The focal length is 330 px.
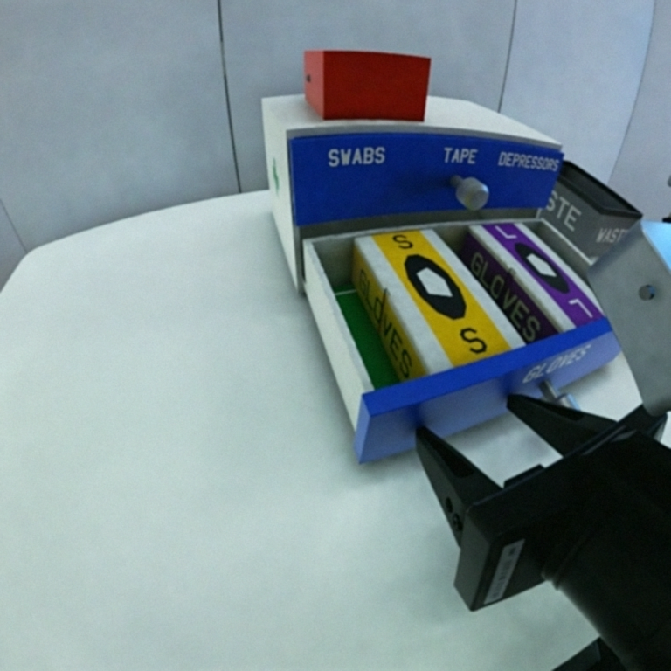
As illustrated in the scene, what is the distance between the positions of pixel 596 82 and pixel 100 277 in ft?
2.814

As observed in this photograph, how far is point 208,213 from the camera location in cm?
39.8

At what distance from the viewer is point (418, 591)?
0.141 m

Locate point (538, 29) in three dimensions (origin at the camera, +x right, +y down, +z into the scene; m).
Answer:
(0.310, -0.468, 0.281)

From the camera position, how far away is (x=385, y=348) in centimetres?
22.5

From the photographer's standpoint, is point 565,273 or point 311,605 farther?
point 565,273

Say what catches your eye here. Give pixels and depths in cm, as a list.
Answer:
- holder [397, 97]: 18.8 cm
- cabinet [383, 166]: 21.0 cm

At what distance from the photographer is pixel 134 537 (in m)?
0.152

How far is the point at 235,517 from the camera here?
0.169m

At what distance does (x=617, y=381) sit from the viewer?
22.9cm

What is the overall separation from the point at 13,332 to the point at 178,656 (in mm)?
376

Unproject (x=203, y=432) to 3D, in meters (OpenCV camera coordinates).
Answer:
(-0.089, 0.065, 0.204)

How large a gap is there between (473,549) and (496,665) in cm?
13.2

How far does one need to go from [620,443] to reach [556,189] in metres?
0.442

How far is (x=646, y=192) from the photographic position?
1.806 feet

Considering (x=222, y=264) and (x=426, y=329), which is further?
(x=222, y=264)

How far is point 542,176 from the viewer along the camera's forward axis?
246 mm

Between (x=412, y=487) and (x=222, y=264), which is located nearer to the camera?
(x=412, y=487)
